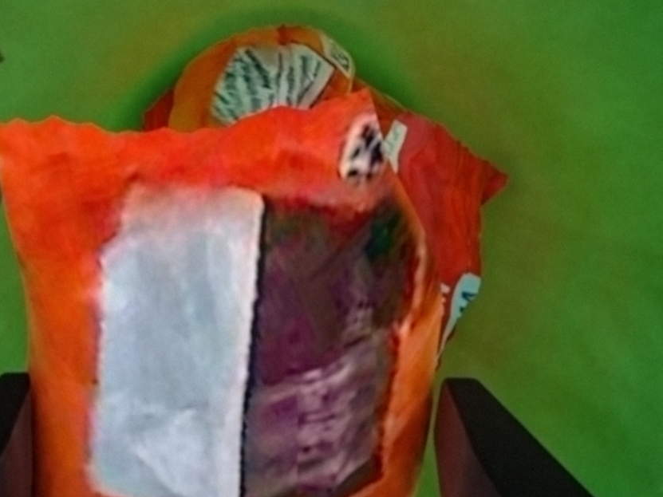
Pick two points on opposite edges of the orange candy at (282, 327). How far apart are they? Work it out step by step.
Physical span ≈ 4.8 cm
Opposite edges: (28, 344), (441, 317)
Apparent span = √((441 - 28)² + (344 - 317)²) = 414 px
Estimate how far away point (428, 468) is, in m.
0.203
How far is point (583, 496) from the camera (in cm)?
8.7
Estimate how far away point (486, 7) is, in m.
0.174
